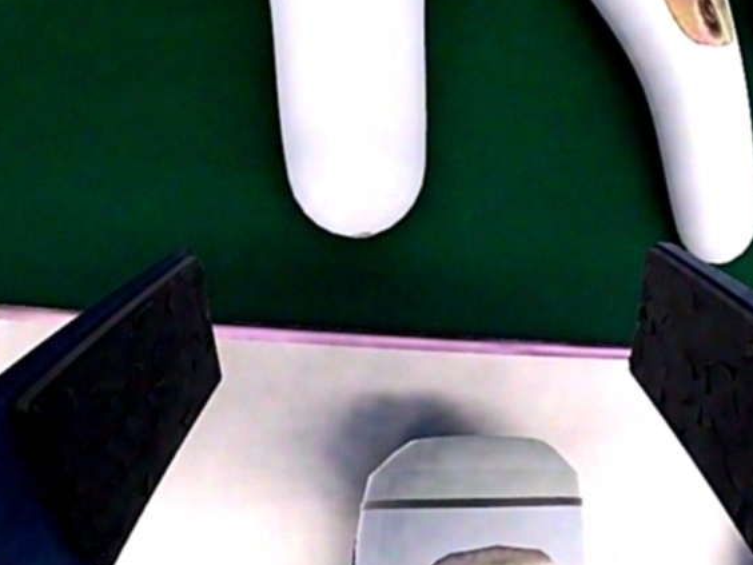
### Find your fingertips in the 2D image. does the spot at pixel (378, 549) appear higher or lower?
The spot at pixel (378, 549) is lower in the 2D image.

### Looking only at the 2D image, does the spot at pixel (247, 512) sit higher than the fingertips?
No.

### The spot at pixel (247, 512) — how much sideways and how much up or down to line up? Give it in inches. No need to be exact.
Needs 2 inches left and 3 inches down to point at the spot at pixel (247, 512).

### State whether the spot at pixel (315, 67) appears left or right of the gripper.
Left, that's it.

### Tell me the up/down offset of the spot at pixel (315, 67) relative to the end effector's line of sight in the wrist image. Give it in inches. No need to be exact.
Offset is 2 inches up.

